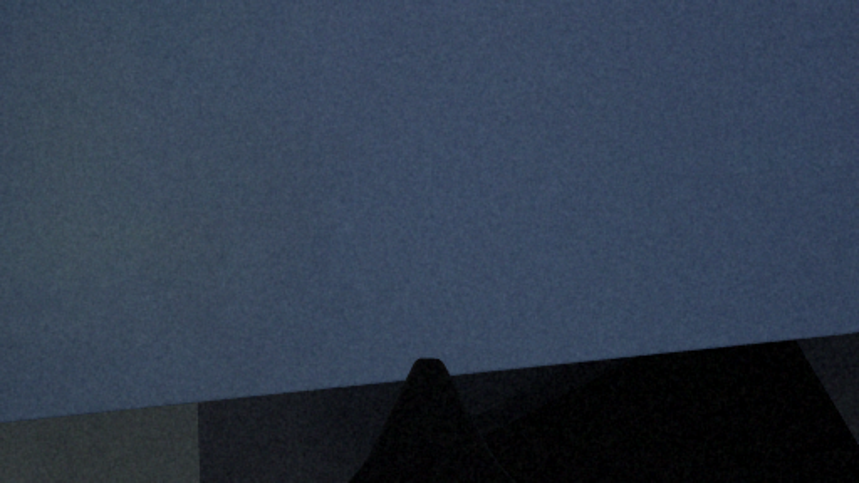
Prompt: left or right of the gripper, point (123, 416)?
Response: Pretty sure it's left.

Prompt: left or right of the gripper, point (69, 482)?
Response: Pretty sure it's left.

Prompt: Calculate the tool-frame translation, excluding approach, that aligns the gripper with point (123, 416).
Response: Shift 21.6 cm left and 25.1 cm down.

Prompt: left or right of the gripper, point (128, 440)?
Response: Pretty sure it's left.

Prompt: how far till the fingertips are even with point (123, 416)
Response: Still 22.4 cm.

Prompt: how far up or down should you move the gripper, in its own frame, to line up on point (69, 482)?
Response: Move 23.2 cm down.

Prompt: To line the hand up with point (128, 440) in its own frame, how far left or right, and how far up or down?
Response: It's 21.5 cm left and 26.9 cm down.

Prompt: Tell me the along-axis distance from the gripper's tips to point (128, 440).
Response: Looks like 21.8 cm.

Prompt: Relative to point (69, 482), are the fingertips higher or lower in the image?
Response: The fingertips are higher in the image.

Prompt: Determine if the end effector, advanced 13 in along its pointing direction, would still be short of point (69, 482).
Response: no

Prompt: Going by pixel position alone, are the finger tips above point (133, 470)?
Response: Yes.

